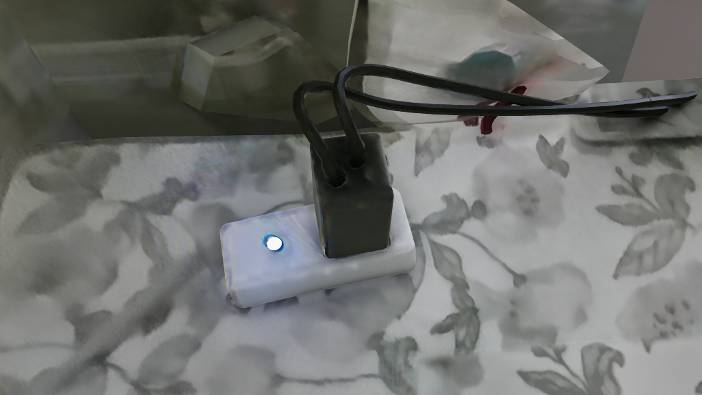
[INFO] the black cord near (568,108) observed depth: 46 cm
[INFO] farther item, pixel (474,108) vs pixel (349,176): pixel (474,108)
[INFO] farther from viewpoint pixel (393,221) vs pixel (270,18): pixel (270,18)
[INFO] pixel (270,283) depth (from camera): 43 cm
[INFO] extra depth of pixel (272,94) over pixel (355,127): 23 cm
